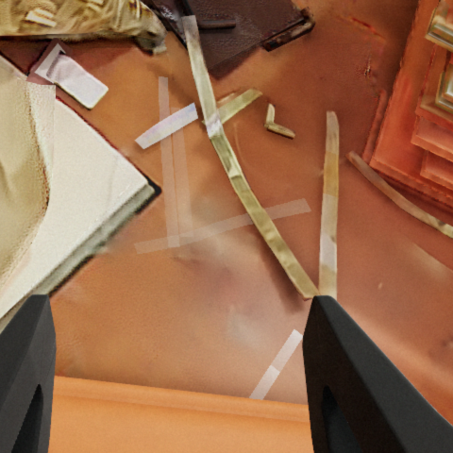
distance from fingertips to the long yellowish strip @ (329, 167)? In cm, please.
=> My estimate: 26.4 cm.
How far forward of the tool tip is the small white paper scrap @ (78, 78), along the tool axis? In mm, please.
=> 237 mm along the approach axis.
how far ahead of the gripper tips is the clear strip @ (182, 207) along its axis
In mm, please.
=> 169 mm more.
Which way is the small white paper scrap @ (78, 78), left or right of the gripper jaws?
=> Pretty sure it's left.
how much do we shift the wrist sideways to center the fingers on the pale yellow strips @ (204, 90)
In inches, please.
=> 0.9 in right to line up with the pale yellow strips @ (204, 90).
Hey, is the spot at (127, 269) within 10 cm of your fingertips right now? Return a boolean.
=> False
